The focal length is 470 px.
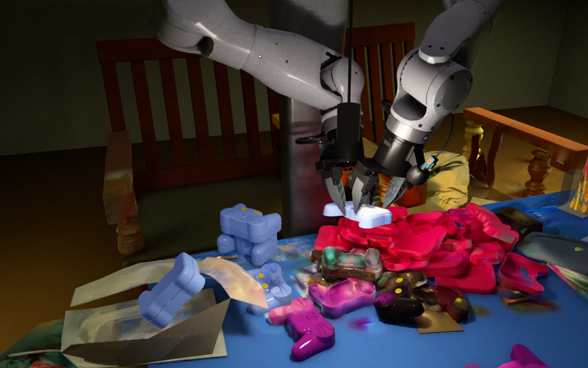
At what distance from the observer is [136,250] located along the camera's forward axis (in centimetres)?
142.8

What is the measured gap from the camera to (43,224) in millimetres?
2221

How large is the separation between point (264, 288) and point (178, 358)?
0.201 meters

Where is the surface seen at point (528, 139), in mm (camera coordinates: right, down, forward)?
(831, -158, 1647)

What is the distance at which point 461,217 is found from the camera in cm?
108.3

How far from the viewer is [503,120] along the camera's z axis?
1790 millimetres

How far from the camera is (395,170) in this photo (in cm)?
77.2

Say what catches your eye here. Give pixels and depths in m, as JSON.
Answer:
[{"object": "pink toy", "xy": [422, 244], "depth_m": 0.924}, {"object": "pale blue toy", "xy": [380, 216], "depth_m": 0.808}, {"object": "colored pencils", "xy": [585, 198], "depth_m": 1.150}, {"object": "translucent bag", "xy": [82, 329], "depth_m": 0.823}, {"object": "dark grey case", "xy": [582, 259], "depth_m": 0.953}, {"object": "purple toy", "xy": [306, 316], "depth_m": 0.822}]

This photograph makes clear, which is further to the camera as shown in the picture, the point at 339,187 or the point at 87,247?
the point at 87,247

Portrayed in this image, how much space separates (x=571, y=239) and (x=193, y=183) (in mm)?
1354

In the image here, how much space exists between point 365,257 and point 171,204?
1.009 metres

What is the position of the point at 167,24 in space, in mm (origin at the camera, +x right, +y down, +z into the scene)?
(-204, -257, 754)

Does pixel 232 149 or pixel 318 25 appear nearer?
pixel 318 25

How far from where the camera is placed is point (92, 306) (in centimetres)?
165.5

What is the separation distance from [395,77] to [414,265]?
138.3 centimetres

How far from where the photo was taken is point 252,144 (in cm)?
195.1

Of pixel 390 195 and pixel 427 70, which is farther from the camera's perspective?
pixel 390 195

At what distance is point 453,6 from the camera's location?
0.801 meters
